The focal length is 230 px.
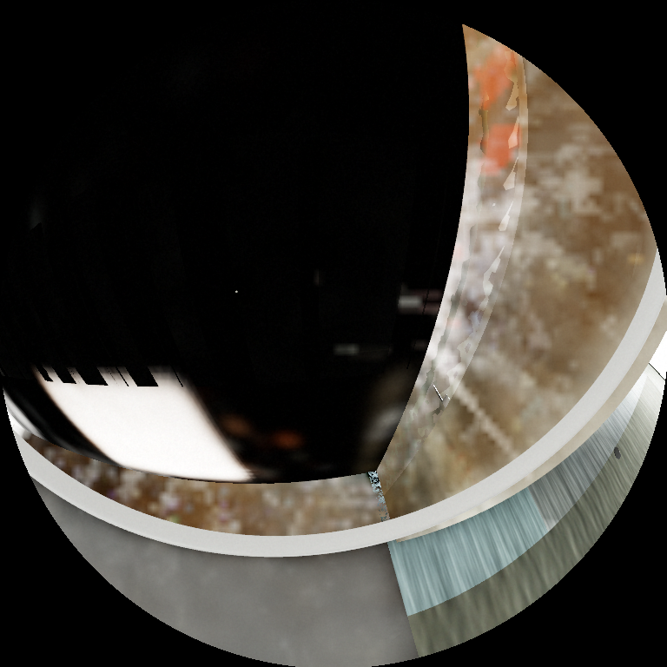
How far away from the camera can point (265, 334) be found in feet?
1.639

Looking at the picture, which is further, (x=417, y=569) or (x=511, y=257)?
(x=417, y=569)

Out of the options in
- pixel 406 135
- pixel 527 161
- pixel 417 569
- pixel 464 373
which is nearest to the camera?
pixel 527 161

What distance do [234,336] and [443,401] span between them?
21.06 inches

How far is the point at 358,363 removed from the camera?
1.958 ft

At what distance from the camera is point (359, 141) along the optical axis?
0.987ft

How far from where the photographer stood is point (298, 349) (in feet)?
1.766

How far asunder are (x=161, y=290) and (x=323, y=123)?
1.470 ft

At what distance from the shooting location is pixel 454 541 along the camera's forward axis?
0.726 meters

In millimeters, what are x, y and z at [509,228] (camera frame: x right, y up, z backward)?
(296, 176, -282)

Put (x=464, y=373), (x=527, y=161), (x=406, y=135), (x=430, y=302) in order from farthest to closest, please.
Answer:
(x=430, y=302), (x=464, y=373), (x=406, y=135), (x=527, y=161)

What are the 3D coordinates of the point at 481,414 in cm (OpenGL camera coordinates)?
(30.4, -16.7, -38.7)

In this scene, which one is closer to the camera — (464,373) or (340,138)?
(340,138)

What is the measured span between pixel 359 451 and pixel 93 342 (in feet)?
3.518

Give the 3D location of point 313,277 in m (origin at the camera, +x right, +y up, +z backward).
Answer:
(-0.040, 0.109, -0.442)

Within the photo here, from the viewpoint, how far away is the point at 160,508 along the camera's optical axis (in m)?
0.771

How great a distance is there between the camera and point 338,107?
257 millimetres

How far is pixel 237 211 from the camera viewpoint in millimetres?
342

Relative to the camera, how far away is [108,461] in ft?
2.756

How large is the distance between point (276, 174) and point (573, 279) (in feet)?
1.565

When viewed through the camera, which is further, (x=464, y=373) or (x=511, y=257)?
(x=464, y=373)

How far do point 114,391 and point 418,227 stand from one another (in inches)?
39.86

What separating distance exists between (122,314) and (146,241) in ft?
0.678
